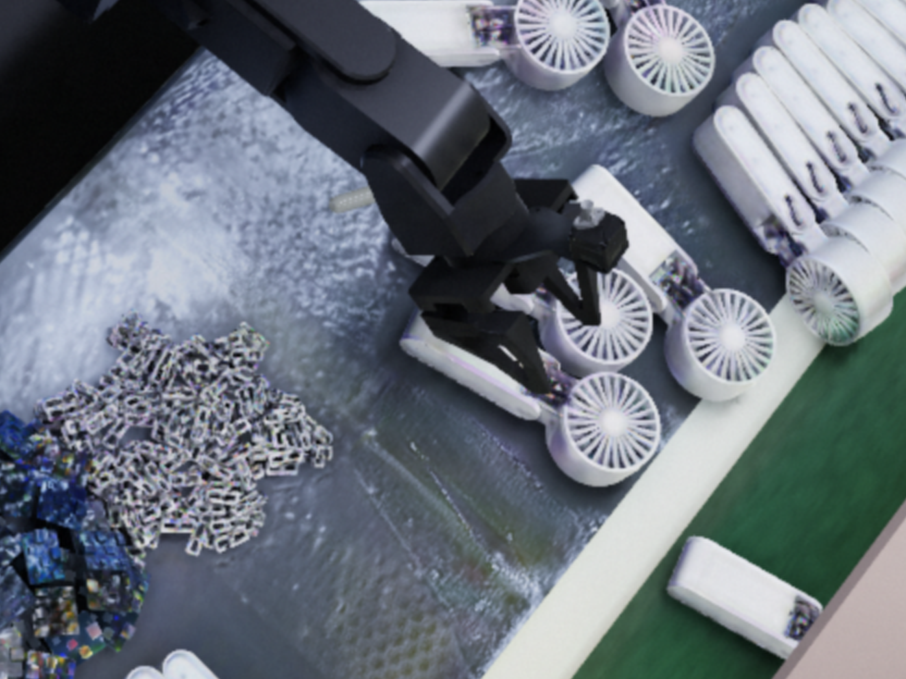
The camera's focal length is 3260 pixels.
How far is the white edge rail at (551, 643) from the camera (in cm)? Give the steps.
Real size ~ 4.5 cm
Edges: (525, 623), (580, 665)
Apparent size = sqrt((580 - 525)**2 + (665 - 623)**2) = 69 px
Distance from the camera = focal length * real size / apparent size = 3260 * 4.5 / 69 = 212.6 cm
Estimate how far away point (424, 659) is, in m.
2.005
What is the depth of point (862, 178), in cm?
216.9
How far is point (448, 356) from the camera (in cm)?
203.1
